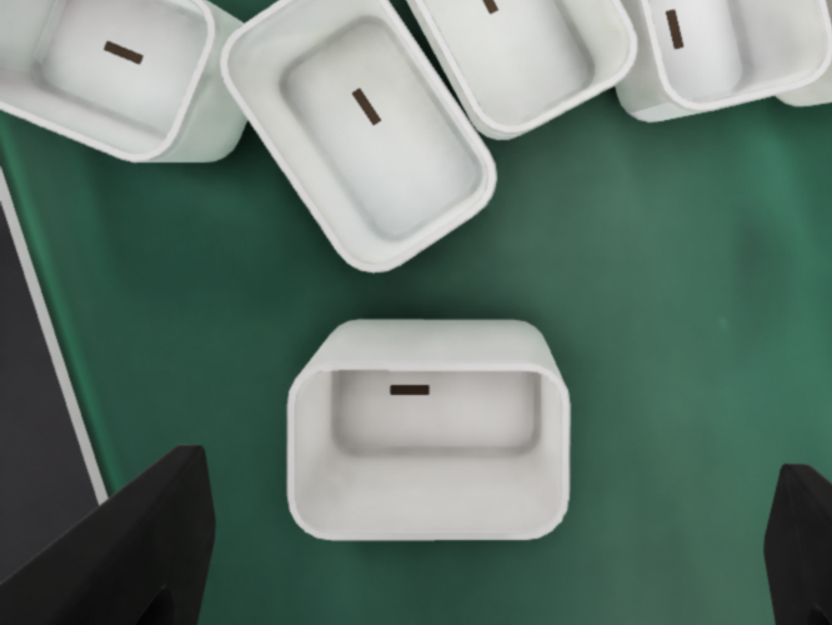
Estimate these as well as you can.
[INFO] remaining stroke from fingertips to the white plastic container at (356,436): 6.5 cm
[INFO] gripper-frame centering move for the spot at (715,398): Right by 4.6 cm, then down by 4.8 cm
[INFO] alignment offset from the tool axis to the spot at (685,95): Right by 3.8 cm, then up by 0.9 cm
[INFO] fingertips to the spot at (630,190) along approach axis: 9.1 cm
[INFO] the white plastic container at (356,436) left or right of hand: Left
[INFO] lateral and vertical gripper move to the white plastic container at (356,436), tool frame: Left by 2.8 cm, then down by 5.2 cm
